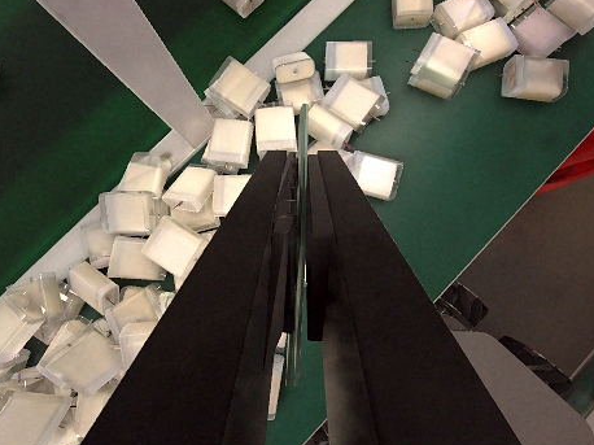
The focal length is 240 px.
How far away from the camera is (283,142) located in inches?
9.36

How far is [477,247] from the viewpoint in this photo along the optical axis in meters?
0.257

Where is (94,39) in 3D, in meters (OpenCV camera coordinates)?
(-0.118, -0.106, 0.129)

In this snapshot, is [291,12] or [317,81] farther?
[291,12]

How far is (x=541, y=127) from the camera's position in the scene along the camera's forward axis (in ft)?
0.878

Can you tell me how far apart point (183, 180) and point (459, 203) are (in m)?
0.292

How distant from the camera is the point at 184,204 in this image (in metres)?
0.243

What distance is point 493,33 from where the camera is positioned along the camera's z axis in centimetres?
26.1

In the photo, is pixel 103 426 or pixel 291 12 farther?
pixel 291 12

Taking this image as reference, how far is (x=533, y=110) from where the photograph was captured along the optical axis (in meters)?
0.270

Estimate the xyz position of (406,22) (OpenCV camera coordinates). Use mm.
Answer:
(129, -238, 282)

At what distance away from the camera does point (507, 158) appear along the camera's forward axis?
26.5cm

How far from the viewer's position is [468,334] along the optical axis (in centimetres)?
66.0

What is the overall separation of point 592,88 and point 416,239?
0.832 feet

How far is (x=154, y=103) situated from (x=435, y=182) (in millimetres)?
282

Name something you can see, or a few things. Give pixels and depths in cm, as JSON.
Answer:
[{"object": "stand pole", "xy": [109, 4], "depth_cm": 12.3}, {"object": "white rectangular block", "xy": [11, 418], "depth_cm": 20.1}]

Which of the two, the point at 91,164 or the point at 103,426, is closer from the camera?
the point at 103,426

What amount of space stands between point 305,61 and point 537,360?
1061 mm
